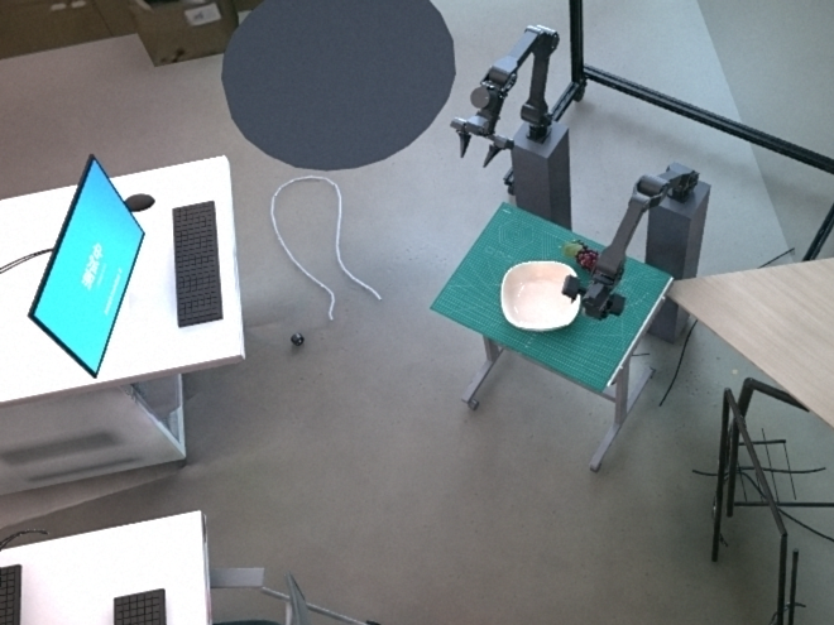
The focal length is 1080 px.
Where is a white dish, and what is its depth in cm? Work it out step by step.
Position in the image: (543, 308)
Edge pixels: (540, 261), (540, 330)
Span in pixels = 330 − 261 = 69 px
Physical span ≈ 21.7 cm
Depth = focal length × physical span / span in pixels = 1080 × 21.7 / 69 = 339.7 cm
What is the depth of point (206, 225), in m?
3.443
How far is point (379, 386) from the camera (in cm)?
402.7
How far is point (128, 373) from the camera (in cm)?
324.9
